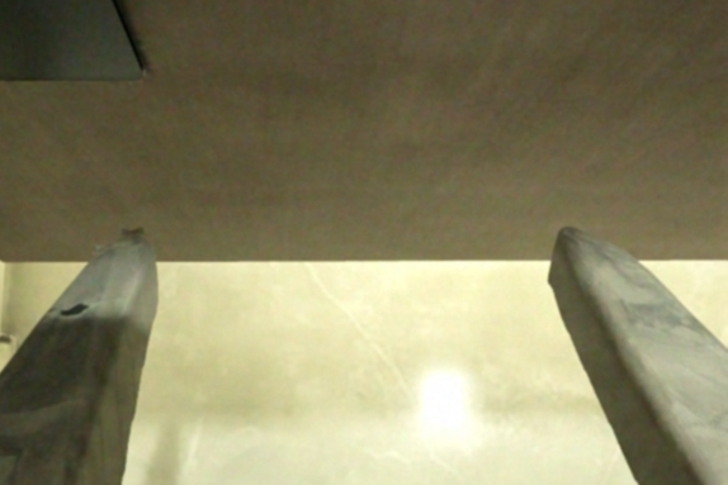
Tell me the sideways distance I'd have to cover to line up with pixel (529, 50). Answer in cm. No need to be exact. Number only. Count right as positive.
+4
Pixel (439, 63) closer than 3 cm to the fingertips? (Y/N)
N.
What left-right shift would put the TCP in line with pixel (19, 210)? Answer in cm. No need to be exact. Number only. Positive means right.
-10
